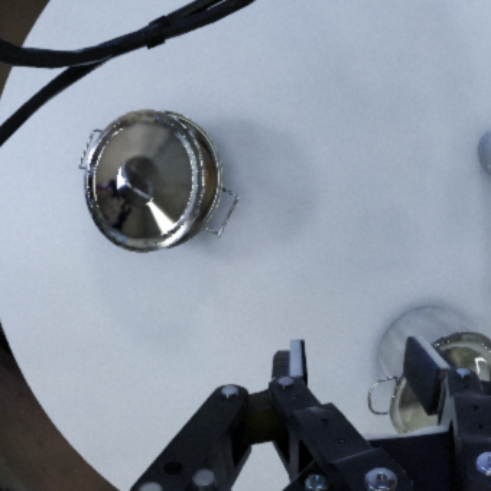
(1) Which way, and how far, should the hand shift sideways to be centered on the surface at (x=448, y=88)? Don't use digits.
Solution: eleven centimetres right
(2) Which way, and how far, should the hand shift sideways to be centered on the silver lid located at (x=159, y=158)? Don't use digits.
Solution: twelve centimetres left
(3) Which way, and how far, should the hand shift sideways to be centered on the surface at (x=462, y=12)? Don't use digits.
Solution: thirteen centimetres right
